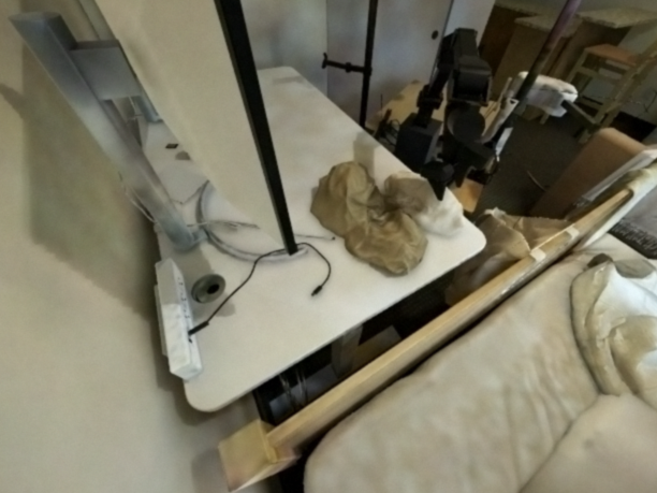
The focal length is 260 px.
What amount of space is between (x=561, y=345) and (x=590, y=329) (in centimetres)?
10.0

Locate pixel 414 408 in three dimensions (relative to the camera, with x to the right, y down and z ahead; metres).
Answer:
(0.242, 0.429, 0.734)

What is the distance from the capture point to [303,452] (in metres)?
0.865

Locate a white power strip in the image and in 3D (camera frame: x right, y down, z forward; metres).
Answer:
[178,304], at (-0.255, 0.094, 0.493)

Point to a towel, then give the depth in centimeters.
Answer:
[653,173], 75.8 centimeters

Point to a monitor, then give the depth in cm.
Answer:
(181, 38), 21.1 cm

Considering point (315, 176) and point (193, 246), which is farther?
point (315, 176)

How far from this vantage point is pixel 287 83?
3.939 ft

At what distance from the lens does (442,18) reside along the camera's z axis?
169.6cm

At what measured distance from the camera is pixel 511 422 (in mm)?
701

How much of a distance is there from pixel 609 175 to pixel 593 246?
69.2 cm

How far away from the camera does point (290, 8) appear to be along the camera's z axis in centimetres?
129.7

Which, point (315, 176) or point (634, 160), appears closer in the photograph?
point (315, 176)

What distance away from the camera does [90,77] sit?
35.6 centimetres

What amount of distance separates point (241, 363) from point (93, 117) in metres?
0.445

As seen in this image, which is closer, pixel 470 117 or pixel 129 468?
pixel 129 468

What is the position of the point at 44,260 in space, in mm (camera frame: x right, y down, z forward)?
(-326, 11, 337)

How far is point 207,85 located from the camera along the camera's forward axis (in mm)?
234

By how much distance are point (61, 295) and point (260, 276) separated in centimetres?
30.8

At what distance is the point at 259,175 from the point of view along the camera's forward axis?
0.290 meters

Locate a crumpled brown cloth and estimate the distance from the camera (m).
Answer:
[373,215], 0.643 m
